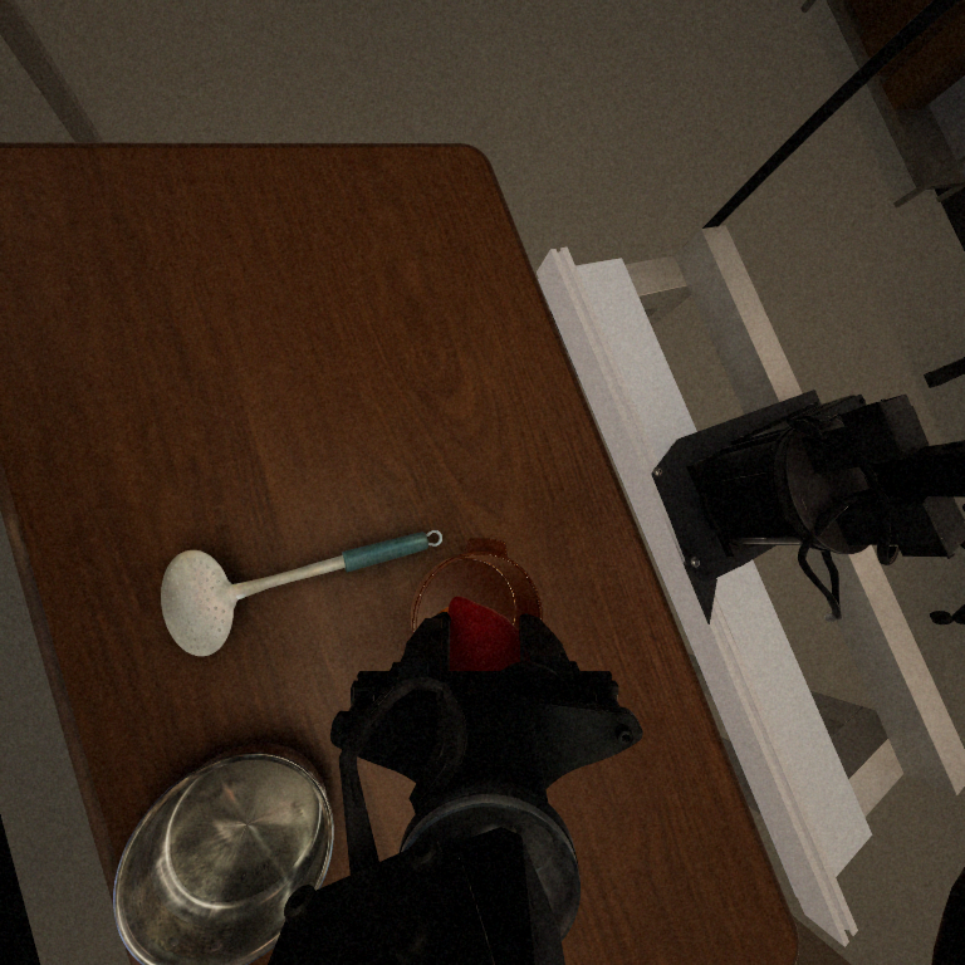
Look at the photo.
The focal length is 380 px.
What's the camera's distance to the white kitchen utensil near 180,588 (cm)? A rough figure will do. 22
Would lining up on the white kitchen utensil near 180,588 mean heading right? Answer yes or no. no
